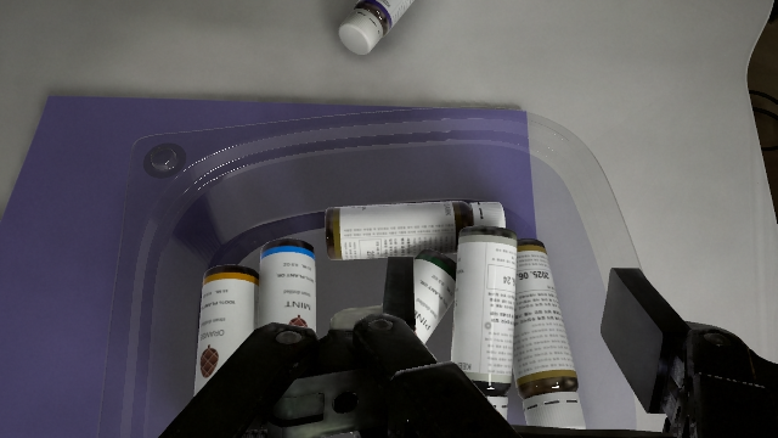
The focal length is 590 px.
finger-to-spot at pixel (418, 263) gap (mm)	78
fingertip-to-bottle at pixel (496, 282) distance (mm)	56
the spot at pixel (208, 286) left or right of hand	left
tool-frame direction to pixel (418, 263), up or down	down
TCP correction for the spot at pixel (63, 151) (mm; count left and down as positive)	[203, -9]
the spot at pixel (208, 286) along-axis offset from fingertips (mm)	62
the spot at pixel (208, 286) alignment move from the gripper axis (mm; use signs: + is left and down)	[108, 30]
